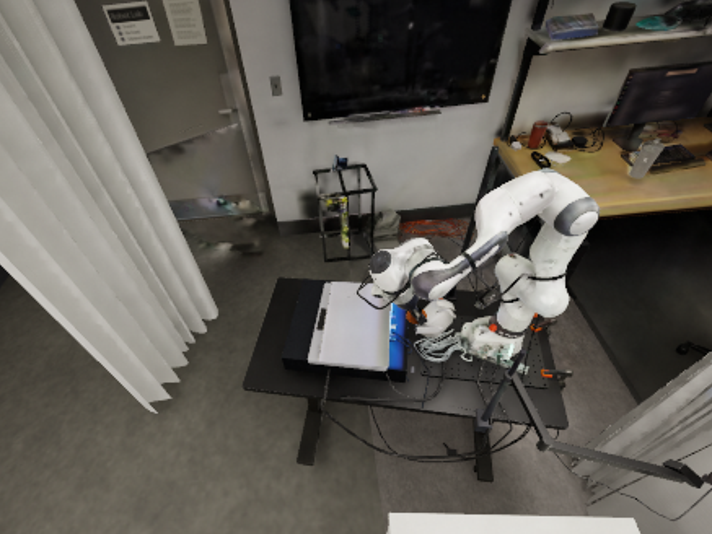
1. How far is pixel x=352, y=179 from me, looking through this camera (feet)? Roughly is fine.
10
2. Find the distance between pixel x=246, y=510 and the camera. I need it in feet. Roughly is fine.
6
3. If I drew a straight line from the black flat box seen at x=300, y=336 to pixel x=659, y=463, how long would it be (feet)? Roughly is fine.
5
